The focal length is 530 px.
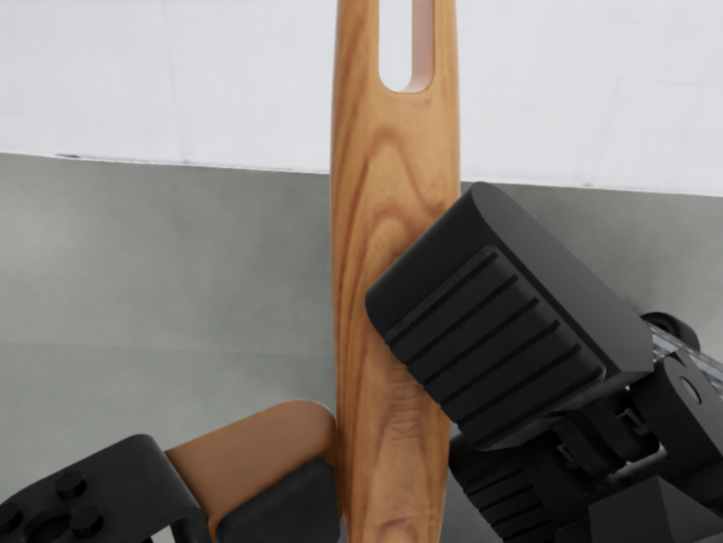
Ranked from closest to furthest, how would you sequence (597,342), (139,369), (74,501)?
(597,342)
(74,501)
(139,369)

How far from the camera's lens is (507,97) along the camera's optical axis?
236mm

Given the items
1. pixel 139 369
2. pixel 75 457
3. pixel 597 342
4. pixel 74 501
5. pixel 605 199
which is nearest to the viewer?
pixel 597 342

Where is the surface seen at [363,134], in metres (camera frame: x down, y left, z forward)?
(-0.020, 0.000, 0.078)

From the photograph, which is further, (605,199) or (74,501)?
(605,199)

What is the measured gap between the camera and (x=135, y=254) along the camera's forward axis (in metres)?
0.984

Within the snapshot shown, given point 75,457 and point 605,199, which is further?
point 75,457

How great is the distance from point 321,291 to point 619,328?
37.04 inches

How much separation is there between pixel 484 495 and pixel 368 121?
73 mm

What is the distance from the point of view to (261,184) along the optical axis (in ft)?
2.997

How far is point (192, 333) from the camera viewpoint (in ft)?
3.458

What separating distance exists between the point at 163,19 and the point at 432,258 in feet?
0.709

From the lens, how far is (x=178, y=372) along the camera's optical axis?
1.099 metres

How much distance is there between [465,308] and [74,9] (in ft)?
0.799

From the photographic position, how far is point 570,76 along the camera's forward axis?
23.0 cm

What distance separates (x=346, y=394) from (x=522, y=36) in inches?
7.63

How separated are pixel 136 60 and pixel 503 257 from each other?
230mm

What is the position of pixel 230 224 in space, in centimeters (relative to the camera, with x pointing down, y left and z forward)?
(-8.3, 23.0, 94.9)

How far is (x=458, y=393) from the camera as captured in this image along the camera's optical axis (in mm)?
69

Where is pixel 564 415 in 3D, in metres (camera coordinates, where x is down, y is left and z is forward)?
(0.019, -0.027, 0.069)

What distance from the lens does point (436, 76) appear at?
0.077 m

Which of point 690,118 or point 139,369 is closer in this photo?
point 690,118

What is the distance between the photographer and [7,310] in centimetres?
105.1
